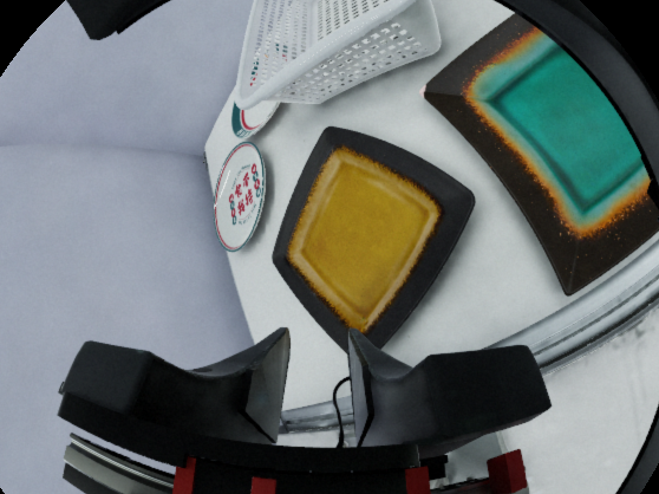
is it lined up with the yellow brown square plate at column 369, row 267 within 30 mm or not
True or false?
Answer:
False
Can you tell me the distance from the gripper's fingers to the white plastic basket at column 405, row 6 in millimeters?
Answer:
223 mm
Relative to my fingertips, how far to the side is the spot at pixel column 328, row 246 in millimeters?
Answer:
9 mm to the right
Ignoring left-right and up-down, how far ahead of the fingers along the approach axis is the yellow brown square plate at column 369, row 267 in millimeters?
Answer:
112 mm
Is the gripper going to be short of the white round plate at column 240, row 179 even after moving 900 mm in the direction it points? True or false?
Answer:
False
